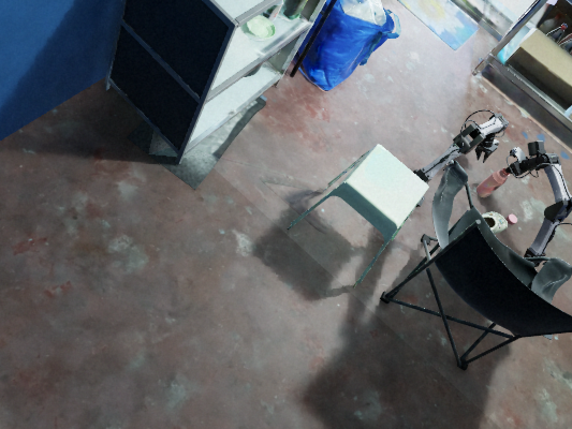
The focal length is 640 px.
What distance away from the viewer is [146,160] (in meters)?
2.80

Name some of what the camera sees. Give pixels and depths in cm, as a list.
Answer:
- pink bottle (501,177): 332.7 cm
- pale square seat (379,186): 258.3 cm
- black folding camp chair (482,272): 231.9 cm

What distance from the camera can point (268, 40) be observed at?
2800 millimetres

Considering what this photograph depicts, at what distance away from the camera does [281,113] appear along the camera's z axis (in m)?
3.23

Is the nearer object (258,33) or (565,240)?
(258,33)

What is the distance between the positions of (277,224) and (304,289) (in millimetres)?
319

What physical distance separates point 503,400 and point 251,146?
1615mm

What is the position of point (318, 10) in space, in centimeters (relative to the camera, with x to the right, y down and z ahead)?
(14.3, -91.0, 287.6)

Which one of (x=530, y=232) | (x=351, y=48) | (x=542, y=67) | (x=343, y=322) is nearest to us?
(x=343, y=322)

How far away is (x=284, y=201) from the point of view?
9.743ft

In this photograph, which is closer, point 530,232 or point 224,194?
point 224,194

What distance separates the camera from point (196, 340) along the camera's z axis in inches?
97.76

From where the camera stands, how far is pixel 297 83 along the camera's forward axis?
3.38 m

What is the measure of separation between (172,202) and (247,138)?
0.54 metres

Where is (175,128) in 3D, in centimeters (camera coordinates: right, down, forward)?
(-46.8, -36.6, 271.7)

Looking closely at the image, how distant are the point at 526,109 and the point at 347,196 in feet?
6.41

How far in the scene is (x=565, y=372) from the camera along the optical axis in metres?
3.09

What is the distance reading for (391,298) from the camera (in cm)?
288.7
